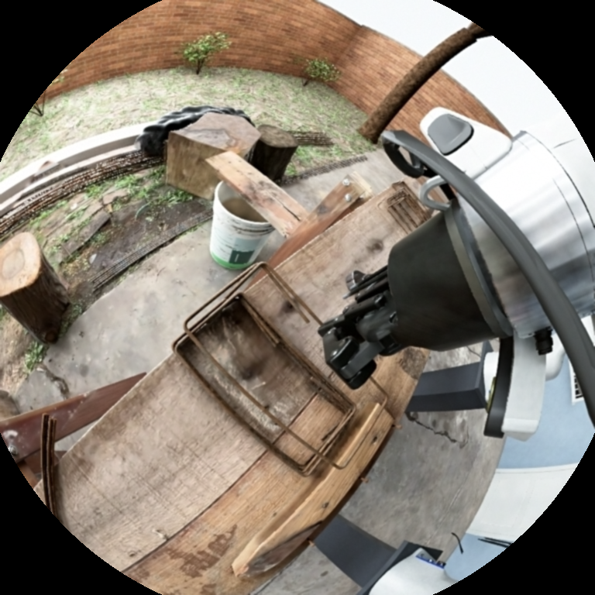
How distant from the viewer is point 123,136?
3.176 ft

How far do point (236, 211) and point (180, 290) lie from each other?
0.48m

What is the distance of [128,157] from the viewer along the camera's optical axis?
101.9cm

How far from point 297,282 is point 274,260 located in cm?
53.6

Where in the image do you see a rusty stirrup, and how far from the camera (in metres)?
[251, 270], 0.218 metres

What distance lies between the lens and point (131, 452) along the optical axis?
0.15 meters

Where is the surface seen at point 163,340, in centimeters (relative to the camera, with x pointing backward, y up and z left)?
(-83.2, -18.3, 57.3)

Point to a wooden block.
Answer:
[268, 548]

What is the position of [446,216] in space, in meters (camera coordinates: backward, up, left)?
(-0.081, 0.036, -0.066)

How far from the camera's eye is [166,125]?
1.01m

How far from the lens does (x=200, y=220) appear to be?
1.13m

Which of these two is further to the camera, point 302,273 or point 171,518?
point 302,273

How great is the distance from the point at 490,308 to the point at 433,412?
175.3 cm

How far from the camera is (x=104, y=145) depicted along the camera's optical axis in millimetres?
900

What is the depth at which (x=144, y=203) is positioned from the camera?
40.75 inches

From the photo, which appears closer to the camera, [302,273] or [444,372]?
[302,273]

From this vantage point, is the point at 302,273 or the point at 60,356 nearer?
the point at 302,273

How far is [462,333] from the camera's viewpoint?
84mm

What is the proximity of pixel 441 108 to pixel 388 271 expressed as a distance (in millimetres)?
103

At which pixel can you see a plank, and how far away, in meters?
[244, 184], 0.794 meters
